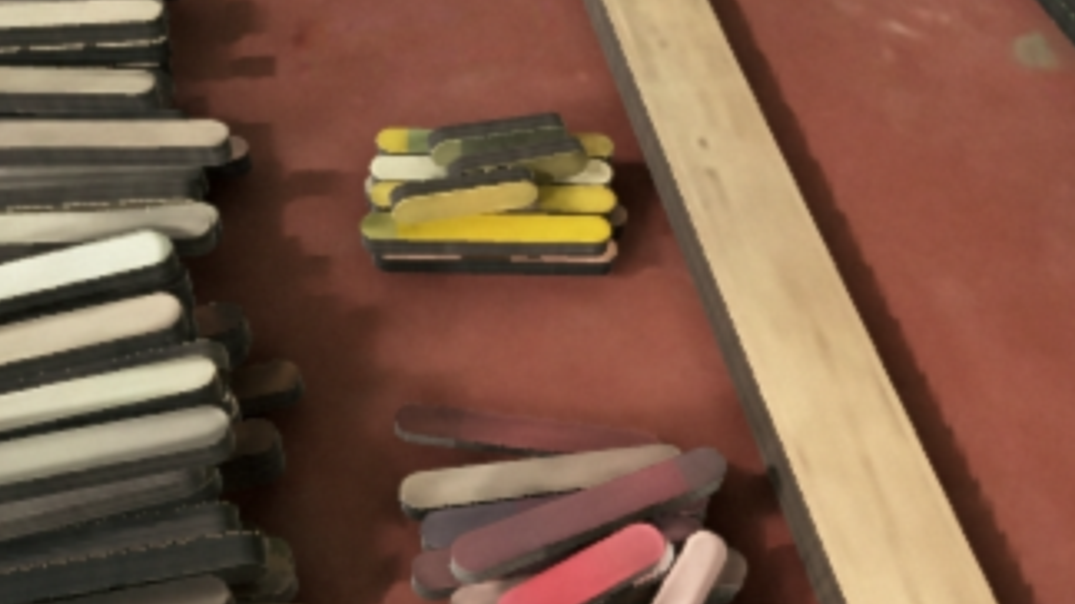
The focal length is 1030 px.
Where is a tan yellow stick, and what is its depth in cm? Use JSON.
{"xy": [426, 207], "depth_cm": 19.5}
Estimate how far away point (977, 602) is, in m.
0.17
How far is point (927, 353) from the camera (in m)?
0.21
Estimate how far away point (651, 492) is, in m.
0.17
